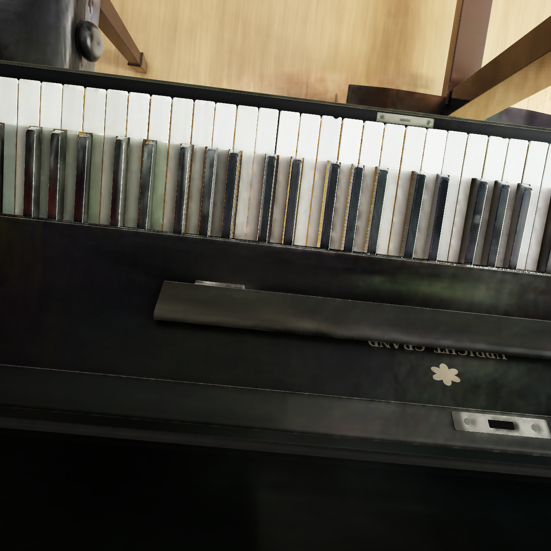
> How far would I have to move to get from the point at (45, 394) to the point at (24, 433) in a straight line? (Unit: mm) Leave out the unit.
101
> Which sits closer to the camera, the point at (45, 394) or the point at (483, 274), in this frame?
point at (45, 394)
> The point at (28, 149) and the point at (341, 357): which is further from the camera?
point at (28, 149)
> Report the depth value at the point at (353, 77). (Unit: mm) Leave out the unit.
1140
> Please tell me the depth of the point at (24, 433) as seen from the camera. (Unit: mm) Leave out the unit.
273
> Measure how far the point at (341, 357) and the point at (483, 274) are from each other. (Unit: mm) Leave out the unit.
176
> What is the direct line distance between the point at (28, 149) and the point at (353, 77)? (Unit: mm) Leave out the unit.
1008
